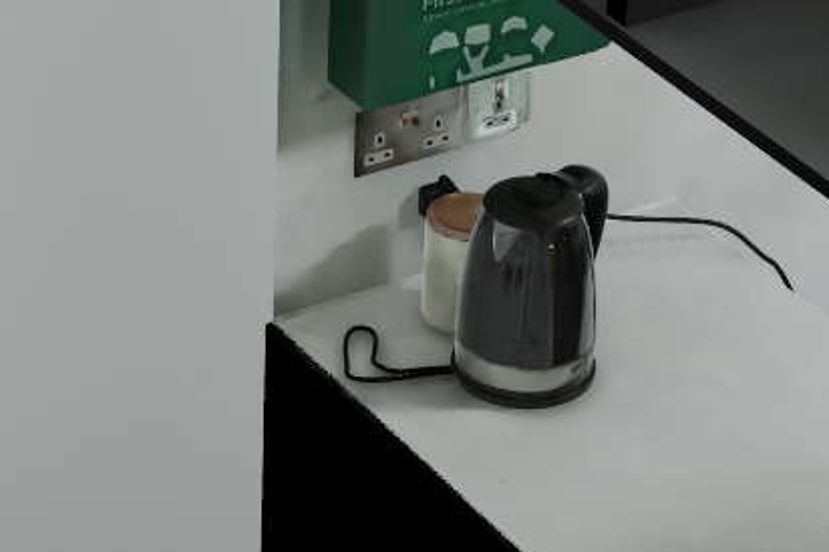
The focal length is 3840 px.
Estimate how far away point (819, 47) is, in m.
3.661
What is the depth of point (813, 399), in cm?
438.6
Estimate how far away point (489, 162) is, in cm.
453.5
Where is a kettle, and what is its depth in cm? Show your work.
Location: (550, 297)
Edges: (520, 390), (539, 173)
Apparent span = √((539 - 520)² + (390 - 173)²) = 218 px
True span ≈ 24.5 cm
Distance from the camera = focal length × true span / apparent span = 3840 × 24.5 / 218 = 431.6 cm
